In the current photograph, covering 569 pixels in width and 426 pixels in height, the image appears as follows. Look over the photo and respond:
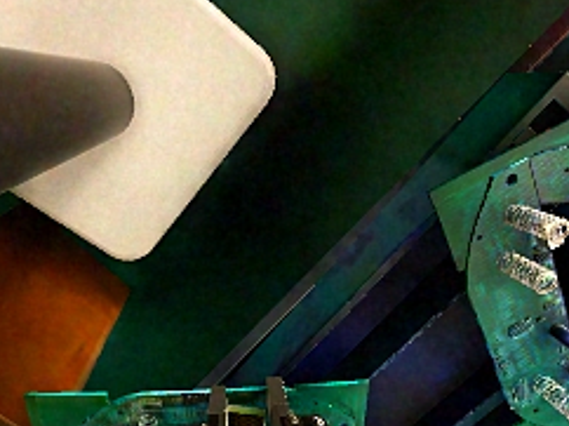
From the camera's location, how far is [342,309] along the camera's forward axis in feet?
0.589

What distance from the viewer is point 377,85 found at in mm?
916

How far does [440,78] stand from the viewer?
36.72 inches

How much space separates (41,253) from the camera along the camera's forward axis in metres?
0.795

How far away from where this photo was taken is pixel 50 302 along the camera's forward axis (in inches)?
28.52

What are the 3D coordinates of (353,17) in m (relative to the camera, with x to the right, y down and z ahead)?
(0.140, -0.427, 0.860)

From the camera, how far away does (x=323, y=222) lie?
101.3 cm

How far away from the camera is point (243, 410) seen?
179 mm

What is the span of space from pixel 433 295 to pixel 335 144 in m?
0.774

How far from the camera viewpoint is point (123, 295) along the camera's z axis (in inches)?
37.26

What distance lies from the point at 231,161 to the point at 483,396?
77.3 centimetres

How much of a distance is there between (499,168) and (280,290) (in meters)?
0.950

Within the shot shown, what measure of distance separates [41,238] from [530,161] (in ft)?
3.147

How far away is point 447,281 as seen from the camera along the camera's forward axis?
20.2 centimetres

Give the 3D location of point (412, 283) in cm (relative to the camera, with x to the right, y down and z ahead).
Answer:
(6.8, 3.9, 21.6)

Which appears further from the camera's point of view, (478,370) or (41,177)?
(41,177)

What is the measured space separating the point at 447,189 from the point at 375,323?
0.103 m

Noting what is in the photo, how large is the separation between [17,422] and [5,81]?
53.5 cm

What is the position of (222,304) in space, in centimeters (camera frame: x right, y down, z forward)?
(-19.1, 26.6, 105.5)
